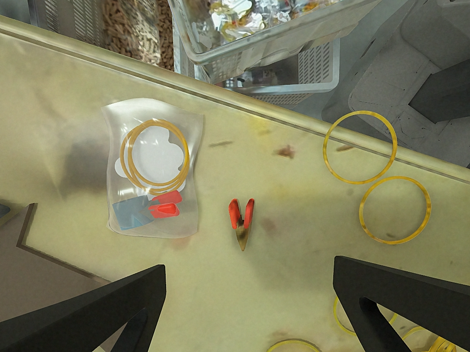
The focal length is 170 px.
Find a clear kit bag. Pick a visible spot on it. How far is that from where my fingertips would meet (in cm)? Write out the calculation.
Where the fingertips would meet: pixel (250, 275), depth ≈ 7.0 cm
Clear kit bag: pixel (165, 197), depth ≈ 10.0 cm
Forward = object depth − fingertip depth = 10.0 − 7.0 = 3.0 cm
Right of the fingertips ≈ -4.7 cm
Down from the fingertips ≈ -2.8 cm
Distance = √(forward² + right² + down²) = √(3.0² + (-4.7)² + (-2.8)²) = 6.2 cm
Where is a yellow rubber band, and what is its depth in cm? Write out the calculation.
Pixel: (362, 204)
Edges: (358, 210), (430, 210)
Span in pixels = 430 − 358 = 72 px
Physical span ≈ 4.8 cm
Depth = focal length × physical span / span in pixels = 170 × 4.8 / 72 = 11.3 cm
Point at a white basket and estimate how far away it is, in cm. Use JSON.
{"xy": [341, 15], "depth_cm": 38.1}
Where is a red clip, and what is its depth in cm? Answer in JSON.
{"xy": [242, 236], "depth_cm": 11.3}
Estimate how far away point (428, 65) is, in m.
0.57
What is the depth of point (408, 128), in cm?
59.3
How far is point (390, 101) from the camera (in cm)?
58.3
